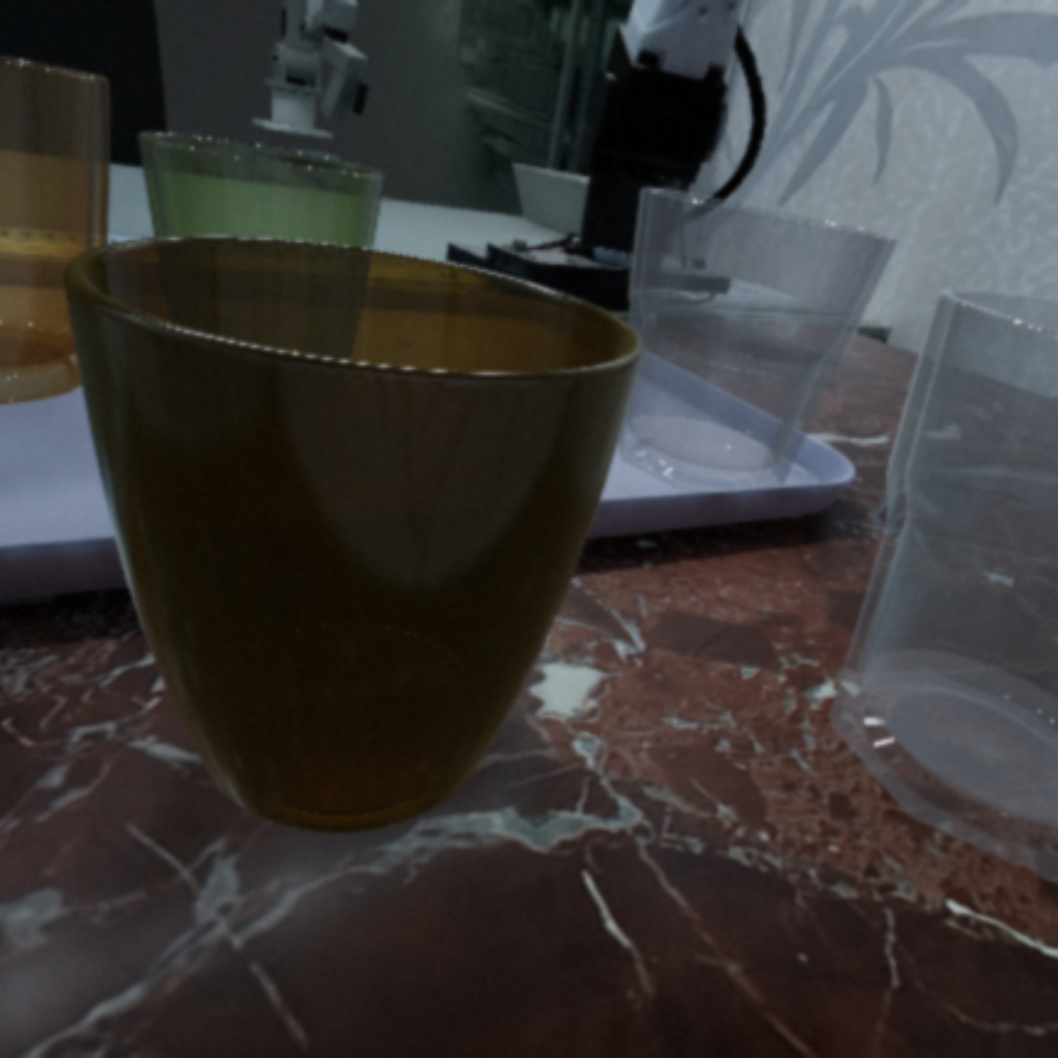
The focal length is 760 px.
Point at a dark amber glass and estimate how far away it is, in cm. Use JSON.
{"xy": [275, 437], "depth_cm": 7.5}
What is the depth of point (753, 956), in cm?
11.3
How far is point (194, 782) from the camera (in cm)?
12.3
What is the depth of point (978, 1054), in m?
0.105
